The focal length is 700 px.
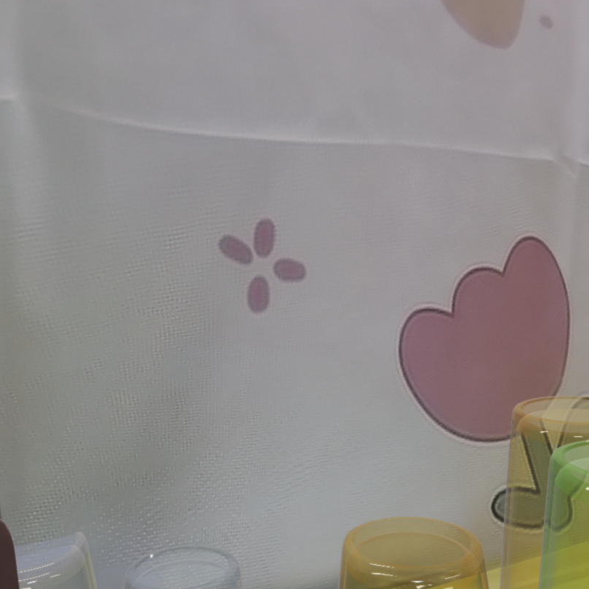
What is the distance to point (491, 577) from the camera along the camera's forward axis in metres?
0.48

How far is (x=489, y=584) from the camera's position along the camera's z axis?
0.47m

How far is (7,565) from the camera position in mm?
92

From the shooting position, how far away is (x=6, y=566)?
0.09 meters
